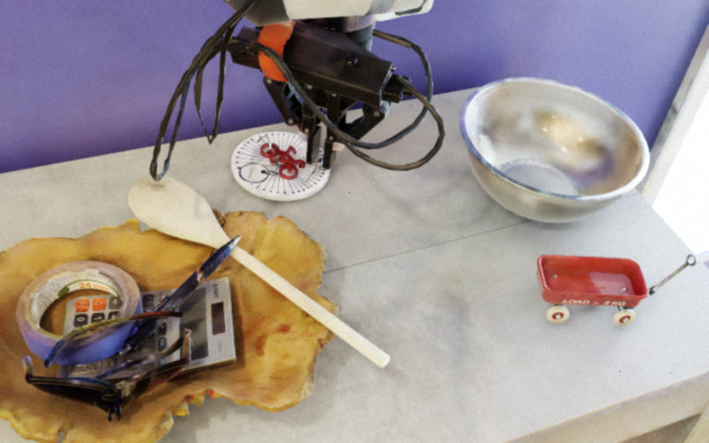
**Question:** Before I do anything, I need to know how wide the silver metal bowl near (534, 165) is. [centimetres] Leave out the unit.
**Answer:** 19.5

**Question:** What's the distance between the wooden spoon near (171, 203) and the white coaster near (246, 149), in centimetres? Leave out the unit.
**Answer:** 15.2

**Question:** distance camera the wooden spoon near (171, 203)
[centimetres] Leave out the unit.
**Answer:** 86.3

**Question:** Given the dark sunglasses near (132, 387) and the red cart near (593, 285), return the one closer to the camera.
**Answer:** dark sunglasses

